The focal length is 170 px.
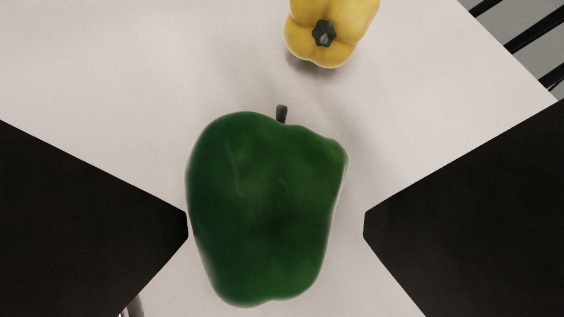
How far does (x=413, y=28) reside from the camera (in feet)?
0.67

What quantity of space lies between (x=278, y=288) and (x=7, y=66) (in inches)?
10.76

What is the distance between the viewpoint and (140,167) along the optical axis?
0.426ft

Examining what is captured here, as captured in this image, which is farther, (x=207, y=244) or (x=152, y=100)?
(x=152, y=100)

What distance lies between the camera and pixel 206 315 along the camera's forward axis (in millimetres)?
109

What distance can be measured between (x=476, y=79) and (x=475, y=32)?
0.255 ft

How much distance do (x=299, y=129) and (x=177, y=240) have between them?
64 mm

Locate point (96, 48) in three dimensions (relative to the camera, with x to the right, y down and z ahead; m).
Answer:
(-0.170, -0.101, 0.155)

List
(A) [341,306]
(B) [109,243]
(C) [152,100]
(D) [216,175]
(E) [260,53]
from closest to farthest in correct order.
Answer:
(B) [109,243]
(D) [216,175]
(A) [341,306]
(C) [152,100]
(E) [260,53]

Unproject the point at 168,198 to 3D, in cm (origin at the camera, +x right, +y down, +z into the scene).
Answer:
(-8.4, 3.0, 12.6)

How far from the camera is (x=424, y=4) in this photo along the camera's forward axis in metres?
0.22

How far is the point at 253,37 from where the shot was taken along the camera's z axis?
17.6cm

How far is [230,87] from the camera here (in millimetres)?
157

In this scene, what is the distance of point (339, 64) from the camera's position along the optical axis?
0.14 metres

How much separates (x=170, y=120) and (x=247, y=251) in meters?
0.13

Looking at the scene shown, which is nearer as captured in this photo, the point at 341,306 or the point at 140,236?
the point at 140,236

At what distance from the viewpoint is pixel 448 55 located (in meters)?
0.20
